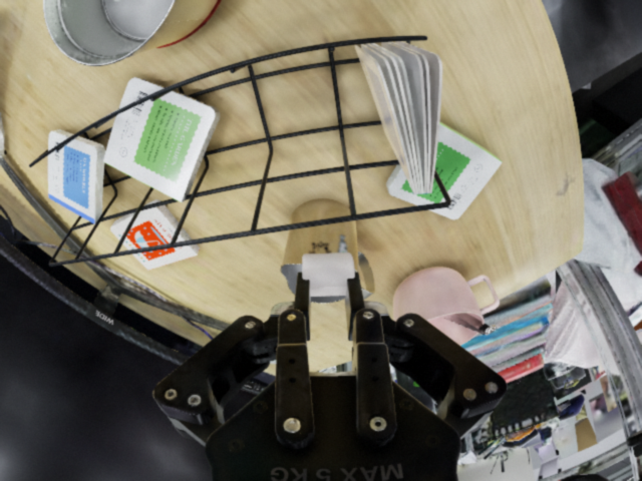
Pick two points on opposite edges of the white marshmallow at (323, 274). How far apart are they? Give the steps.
Real size ≈ 3.0 cm
Opposite edges: (302, 275), (355, 273)
Size in pixels = √((355 - 302)² + (275 - 273)²) = 53 px
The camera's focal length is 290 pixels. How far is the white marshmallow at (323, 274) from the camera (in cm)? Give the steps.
Depth = focal length · real size / size in pixels = 290 · 3.0 / 53 = 16.4 cm
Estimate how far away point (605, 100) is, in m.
0.72
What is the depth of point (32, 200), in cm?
26.1
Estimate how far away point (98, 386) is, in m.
0.30
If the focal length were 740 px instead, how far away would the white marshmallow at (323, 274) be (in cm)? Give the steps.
Depth = focal length · real size / size in pixels = 740 · 3.0 / 53 = 41.9 cm
